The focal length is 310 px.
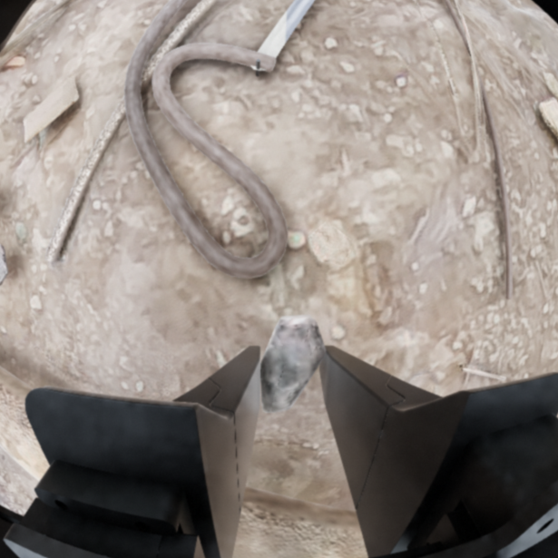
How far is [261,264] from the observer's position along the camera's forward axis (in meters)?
0.15

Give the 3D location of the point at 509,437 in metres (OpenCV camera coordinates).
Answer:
(0.038, 0.025, 0.035)

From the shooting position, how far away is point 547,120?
161mm

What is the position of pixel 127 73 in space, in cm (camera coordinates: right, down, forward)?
(-8.9, -12.6, 14.2)

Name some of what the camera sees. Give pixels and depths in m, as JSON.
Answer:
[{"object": "looped grey rod", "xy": [293, 15], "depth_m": 0.155}, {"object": "flat beige rectangular block", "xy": [35, 125], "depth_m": 0.151}, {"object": "thin brown rod", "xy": [504, 189], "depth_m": 0.162}]

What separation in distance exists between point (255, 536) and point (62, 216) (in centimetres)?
20.3

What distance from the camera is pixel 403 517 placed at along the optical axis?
45mm

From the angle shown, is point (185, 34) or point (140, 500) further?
point (185, 34)

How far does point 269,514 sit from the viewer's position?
11.4cm

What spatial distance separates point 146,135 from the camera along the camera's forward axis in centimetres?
14.6

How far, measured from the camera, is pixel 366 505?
61 mm

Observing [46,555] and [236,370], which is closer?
[46,555]

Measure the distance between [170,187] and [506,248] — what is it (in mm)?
206

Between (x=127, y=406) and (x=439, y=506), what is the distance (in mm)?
54

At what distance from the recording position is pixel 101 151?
0.15m

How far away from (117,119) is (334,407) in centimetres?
19.1

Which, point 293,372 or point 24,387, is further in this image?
point 24,387

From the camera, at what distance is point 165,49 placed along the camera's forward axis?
0.15 m
